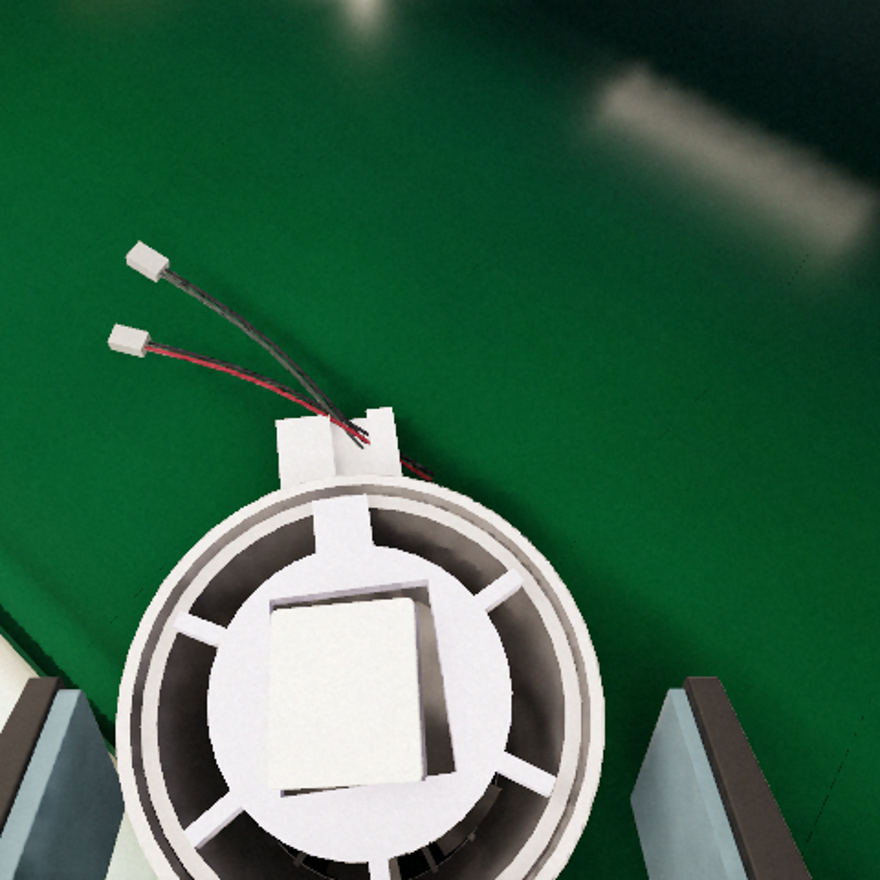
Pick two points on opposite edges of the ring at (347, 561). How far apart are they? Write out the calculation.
Real size: about 3.7 cm
Edges: (209, 696), (509, 680)
Size in the image = sqrt((509 - 209)^2 + (696 - 680)^2) = 300 px
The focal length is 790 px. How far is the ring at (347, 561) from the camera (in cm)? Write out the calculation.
Depth = focal length * real size / size in the image = 790 * 3.7 / 300 = 9.7 cm
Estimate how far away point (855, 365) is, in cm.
18.6
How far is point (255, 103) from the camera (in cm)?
22.6
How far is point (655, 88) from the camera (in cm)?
22.9
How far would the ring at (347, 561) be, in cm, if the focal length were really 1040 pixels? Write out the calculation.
Depth = focal length * real size / size in the image = 1040 * 3.7 / 300 = 12.8 cm
